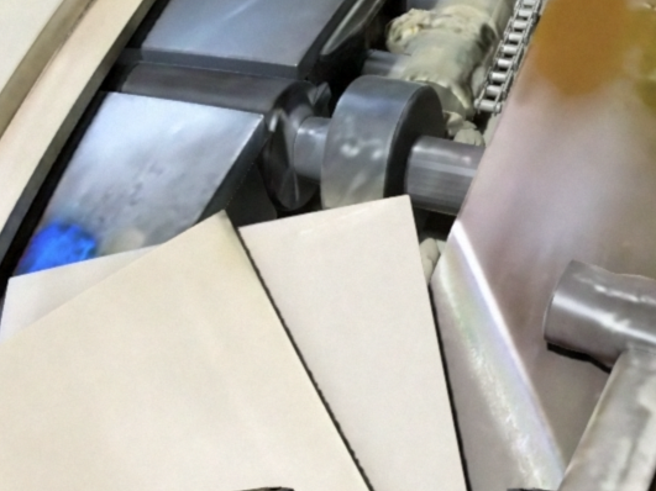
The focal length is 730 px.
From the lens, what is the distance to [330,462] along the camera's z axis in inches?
9.00

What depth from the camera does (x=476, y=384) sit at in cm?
26.4

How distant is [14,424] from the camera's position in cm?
26.1

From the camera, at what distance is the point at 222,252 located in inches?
11.44

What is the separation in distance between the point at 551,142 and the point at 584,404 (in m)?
0.13

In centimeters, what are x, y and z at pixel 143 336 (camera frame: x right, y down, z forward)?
(-7.1, 3.4, 27.4)

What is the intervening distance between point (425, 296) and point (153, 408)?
109 mm

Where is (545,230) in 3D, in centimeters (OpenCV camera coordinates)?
(9.1, -0.7, 30.0)

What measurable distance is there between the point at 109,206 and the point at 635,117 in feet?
0.89

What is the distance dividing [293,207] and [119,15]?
0.17 metres

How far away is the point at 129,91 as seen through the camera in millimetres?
452

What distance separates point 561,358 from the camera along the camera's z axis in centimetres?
26.3

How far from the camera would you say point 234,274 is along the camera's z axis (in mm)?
283

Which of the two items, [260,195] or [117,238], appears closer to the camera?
[117,238]

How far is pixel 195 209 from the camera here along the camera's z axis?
0.36 metres

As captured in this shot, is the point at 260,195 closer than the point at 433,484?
No
